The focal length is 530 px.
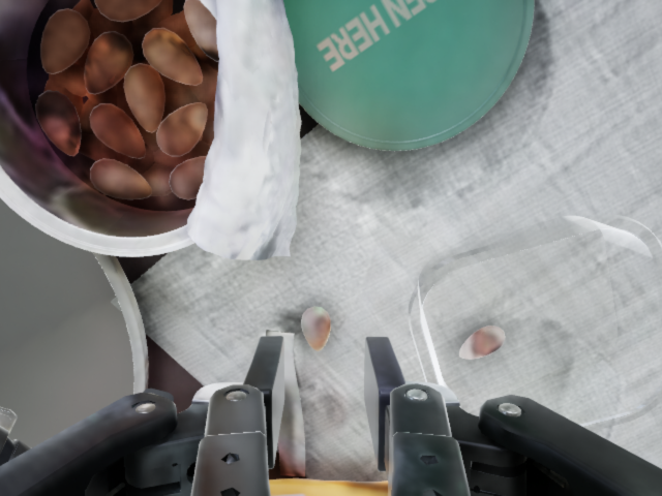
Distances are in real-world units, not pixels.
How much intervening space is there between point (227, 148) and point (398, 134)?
0.08m

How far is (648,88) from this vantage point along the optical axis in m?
0.20

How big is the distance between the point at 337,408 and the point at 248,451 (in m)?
0.16

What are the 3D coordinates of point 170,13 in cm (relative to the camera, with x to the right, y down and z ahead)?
(-4.9, -7.1, 16.0)

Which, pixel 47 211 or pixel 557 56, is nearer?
pixel 47 211

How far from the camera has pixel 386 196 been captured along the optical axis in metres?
0.21

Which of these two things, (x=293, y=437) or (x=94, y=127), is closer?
(x=94, y=127)

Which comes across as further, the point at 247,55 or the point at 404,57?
the point at 404,57

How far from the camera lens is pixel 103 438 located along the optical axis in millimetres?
98

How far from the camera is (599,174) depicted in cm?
20.6

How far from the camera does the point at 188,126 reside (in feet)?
0.53

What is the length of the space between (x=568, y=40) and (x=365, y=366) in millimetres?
133

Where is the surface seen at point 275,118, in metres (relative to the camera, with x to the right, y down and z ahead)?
(-0.015, -0.034, 0.139)

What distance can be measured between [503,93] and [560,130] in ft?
0.10

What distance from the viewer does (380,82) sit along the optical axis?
7.28 inches

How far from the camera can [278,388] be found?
14.2 centimetres

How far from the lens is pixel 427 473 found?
8.3 cm
